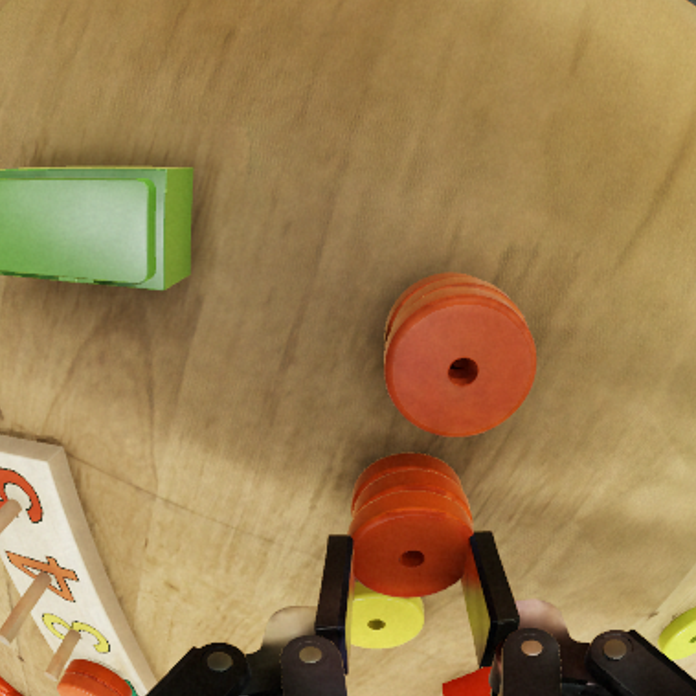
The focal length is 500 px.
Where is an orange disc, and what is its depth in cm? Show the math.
Position in the image: (465, 325)
Edge pixels: (384, 361), (535, 361)
Apparent span = 535 - 384 = 151 px
Actual span ~ 3.6 cm
Depth = focal length * actual span / apparent span = 500 * 3.6 / 151 = 11.9 cm
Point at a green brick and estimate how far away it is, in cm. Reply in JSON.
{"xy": [85, 213], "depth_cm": 11.3}
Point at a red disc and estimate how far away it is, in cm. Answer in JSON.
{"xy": [410, 542], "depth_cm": 12.3}
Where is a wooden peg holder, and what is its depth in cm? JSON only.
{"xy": [83, 606], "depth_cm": 16.2}
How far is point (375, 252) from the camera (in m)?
0.140
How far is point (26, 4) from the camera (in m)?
0.120
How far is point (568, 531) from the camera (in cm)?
16.4
